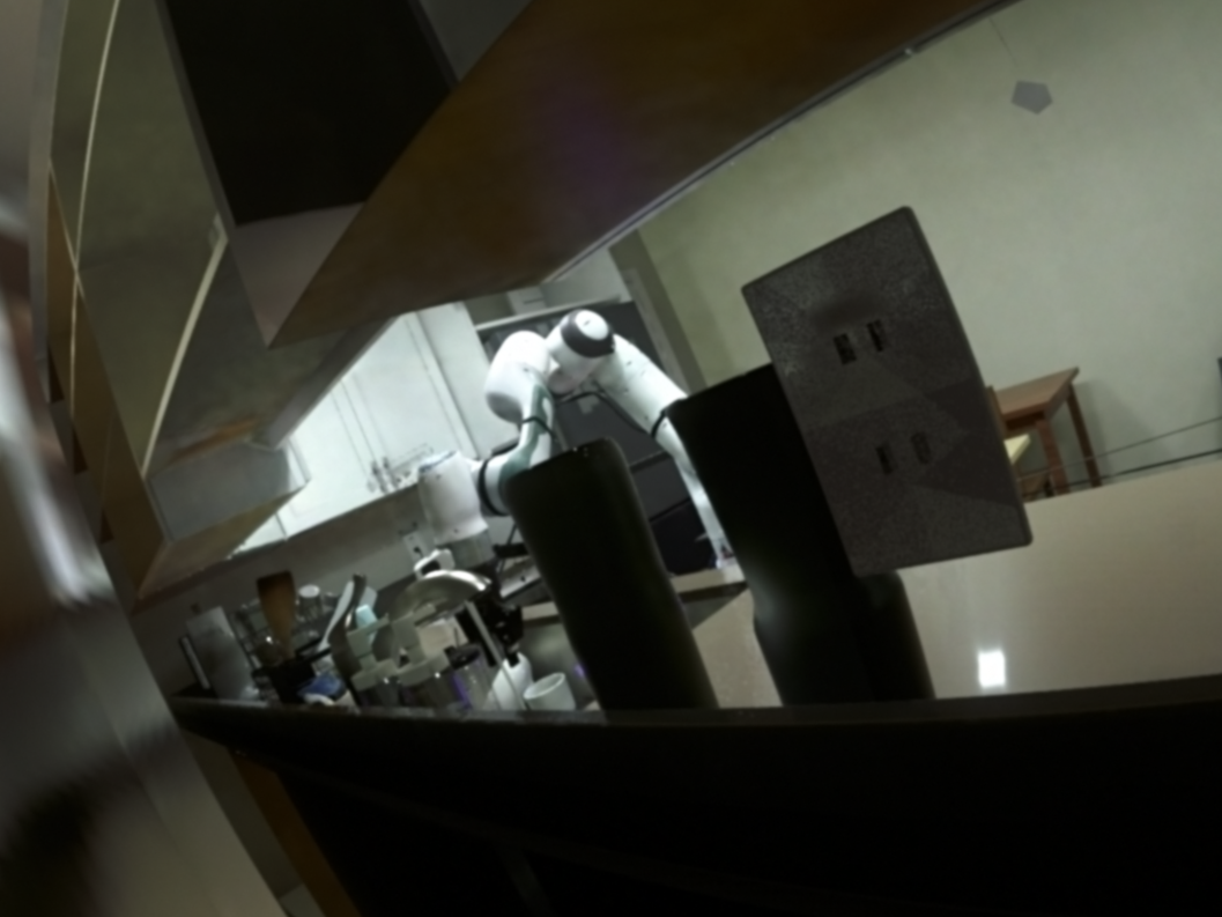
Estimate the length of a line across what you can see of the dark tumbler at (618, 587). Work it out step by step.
Real size ≈ 9.0 cm
Endpoints: (557, 612), (665, 569)
Size in the image = √((665 − 557)² + (612 − 569)²) = 116 px
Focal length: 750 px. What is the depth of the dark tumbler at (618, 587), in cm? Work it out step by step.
Distance from the camera = focal length × real size / size in the image = 750 × 9.0 / 116 = 58.2 cm
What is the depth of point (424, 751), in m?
0.65
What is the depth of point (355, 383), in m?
2.82
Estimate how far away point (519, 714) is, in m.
0.53
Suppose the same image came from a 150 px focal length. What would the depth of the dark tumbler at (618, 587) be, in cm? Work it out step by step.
Distance from the camera = focal length × real size / size in the image = 150 × 9.0 / 116 = 11.6 cm
